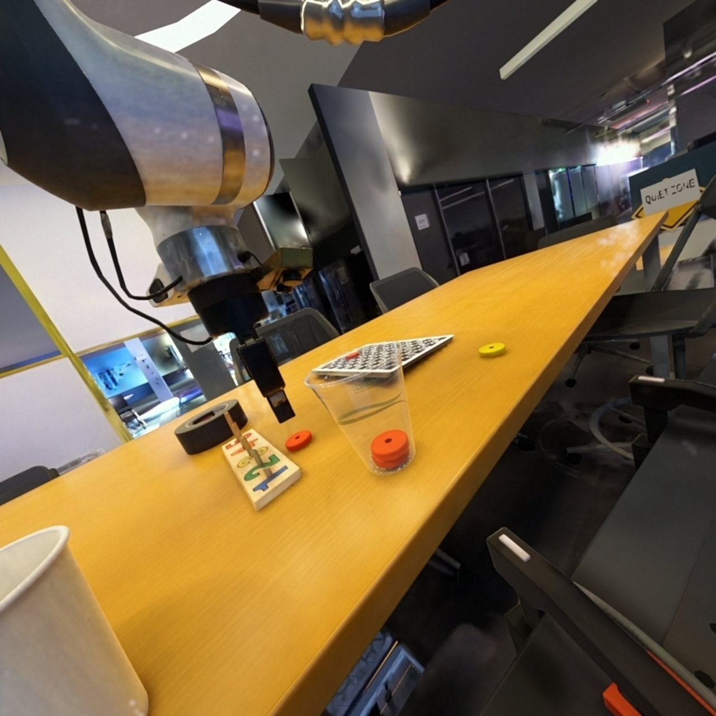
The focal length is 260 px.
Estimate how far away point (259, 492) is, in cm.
27.3
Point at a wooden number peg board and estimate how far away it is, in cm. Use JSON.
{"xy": [264, 475], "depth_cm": 30.0}
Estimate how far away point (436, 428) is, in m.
0.28
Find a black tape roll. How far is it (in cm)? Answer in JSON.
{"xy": [196, 428], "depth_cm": 46.3}
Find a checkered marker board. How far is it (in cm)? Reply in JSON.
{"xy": [419, 351], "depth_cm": 50.9}
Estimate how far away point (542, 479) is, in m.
1.29
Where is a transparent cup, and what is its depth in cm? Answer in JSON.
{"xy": [353, 390], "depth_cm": 20.3}
